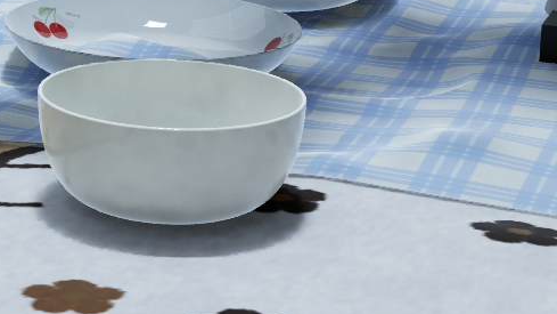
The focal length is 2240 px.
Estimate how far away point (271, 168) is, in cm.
111.5
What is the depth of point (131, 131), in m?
1.089
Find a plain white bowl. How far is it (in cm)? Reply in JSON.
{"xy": [148, 167], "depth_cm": 109.2}
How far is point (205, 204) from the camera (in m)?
1.103
